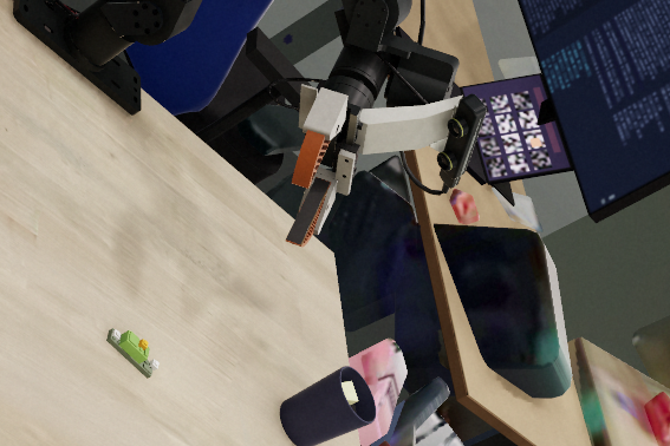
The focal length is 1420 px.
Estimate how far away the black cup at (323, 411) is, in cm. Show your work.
Actual size ≈ 11.3 cm
Edges: (285, 431), (369, 388)
Size in the image = sqrt((369 - 285)^2 + (431 - 388)^2) = 94 px
Distance from the camera = focal length * actual size / size in the image = 1420 * 11.3 / 94 = 170.7 cm
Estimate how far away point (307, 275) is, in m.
1.889
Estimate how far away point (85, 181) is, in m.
1.540
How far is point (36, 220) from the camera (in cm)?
143.1
